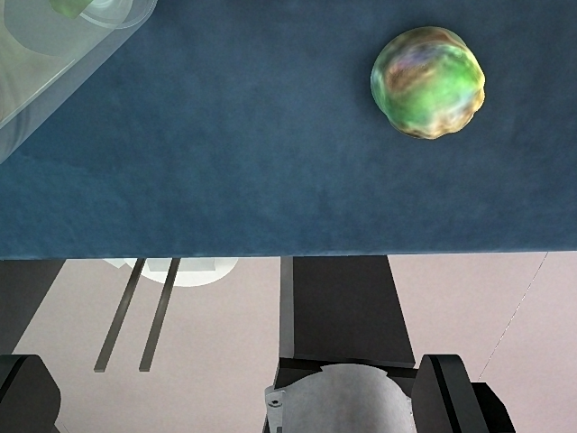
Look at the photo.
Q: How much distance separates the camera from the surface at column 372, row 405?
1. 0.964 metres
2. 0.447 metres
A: 2.
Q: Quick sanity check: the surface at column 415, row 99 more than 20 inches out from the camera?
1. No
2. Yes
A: 1.
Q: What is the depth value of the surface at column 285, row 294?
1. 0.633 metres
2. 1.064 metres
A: 1.
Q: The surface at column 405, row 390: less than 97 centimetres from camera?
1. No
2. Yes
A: 2.
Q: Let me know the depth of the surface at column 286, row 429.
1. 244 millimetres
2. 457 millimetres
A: 2.
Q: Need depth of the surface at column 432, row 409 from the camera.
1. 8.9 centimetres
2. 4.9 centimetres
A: 1.
